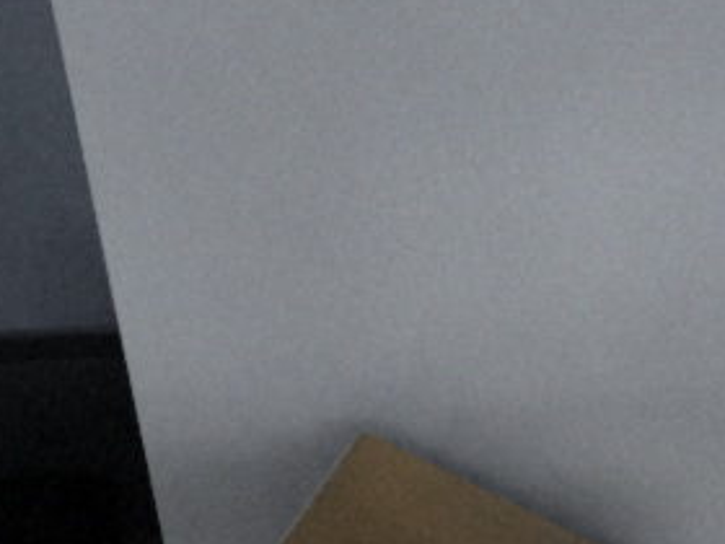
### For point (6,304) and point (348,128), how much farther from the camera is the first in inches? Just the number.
38.8

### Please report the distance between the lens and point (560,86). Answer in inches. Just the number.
6.0

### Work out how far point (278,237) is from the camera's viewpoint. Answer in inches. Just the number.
6.9

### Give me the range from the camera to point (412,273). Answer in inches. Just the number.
6.5

